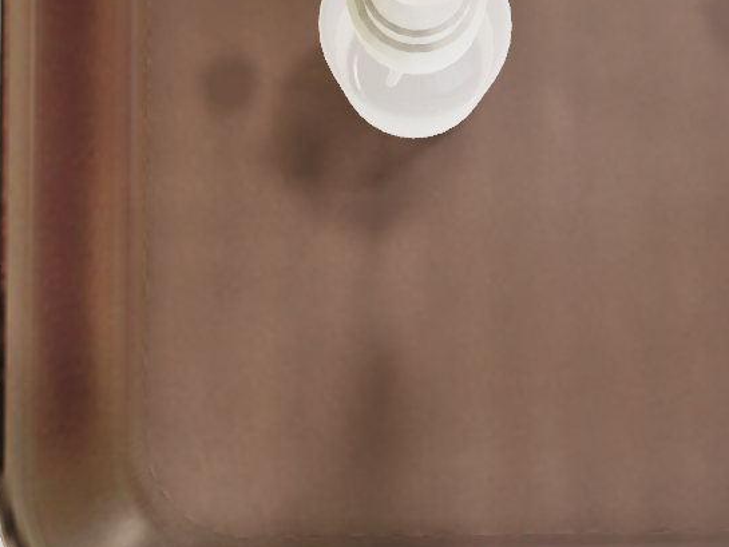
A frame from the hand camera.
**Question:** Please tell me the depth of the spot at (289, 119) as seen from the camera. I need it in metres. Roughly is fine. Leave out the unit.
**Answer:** 0.21

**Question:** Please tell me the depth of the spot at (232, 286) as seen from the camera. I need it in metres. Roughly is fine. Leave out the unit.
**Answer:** 0.22

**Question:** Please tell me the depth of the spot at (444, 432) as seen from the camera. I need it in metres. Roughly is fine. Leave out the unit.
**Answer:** 0.22

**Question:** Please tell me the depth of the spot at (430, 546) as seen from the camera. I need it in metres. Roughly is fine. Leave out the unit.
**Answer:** 0.22

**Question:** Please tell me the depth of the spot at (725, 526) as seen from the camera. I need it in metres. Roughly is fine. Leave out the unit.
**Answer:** 0.22

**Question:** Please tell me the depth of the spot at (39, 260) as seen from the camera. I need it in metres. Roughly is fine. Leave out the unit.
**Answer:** 0.20

